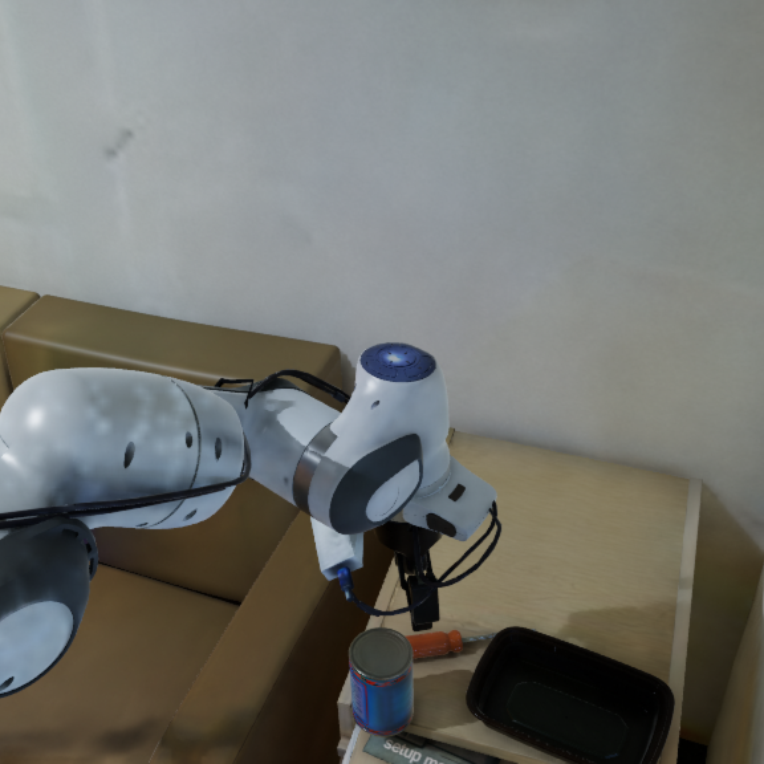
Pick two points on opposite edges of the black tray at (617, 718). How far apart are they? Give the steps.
Real size ≈ 14.1 cm
Edge pixels: (550, 755), (592, 651)
Apparent size = sqrt((592 - 550)^2 + (755 - 651)^2) = 112 px
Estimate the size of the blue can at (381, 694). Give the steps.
Real size ≈ 13.5 cm
Edge pixels: (379, 627), (383, 737)
Apparent size = sqrt((383 - 379)^2 + (737 - 627)^2) = 110 px
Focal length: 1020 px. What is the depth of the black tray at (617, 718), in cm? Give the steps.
Distance = focal length * real size / apparent size = 1020 * 14.1 / 112 = 128.4 cm
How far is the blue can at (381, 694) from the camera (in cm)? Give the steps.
Distance = focal length * real size / apparent size = 1020 * 13.5 / 110 = 125.2 cm
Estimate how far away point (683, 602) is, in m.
1.346
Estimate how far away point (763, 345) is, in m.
1.355
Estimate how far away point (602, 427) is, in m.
1.540
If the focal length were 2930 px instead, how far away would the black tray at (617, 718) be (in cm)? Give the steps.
Distance = focal length * real size / apparent size = 2930 * 14.1 / 112 = 368.9 cm
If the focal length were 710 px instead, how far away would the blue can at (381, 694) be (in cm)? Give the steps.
Distance = focal length * real size / apparent size = 710 * 13.5 / 110 = 87.1 cm
